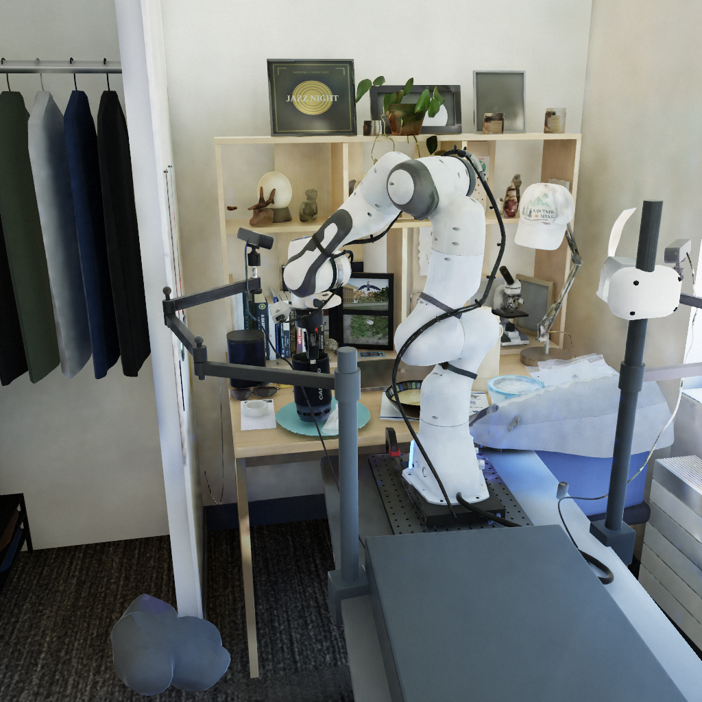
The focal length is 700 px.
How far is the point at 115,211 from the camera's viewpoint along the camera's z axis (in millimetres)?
1809

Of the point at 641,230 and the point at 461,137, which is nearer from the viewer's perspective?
the point at 641,230

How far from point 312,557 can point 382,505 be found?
118.7 cm

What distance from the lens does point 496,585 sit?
1.157 metres

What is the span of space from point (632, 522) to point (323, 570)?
110.3 centimetres

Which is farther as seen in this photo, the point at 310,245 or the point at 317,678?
the point at 317,678

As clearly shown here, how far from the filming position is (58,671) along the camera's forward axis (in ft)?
6.933

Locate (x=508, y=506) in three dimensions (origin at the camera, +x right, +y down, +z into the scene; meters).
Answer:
(0.346, 0.341, 1.541)

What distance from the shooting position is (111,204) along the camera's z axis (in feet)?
5.902

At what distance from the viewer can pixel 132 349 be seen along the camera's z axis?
6.317 feet

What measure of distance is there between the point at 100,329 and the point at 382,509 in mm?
931

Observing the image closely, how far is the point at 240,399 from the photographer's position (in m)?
2.134

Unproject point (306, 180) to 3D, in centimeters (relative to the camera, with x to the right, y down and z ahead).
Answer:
(-15.4, -59.3, 244.1)

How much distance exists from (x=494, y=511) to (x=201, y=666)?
999mm

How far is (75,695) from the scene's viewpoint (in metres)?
2.024

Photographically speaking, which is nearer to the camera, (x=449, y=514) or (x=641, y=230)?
(x=641, y=230)

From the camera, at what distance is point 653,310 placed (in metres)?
1.269
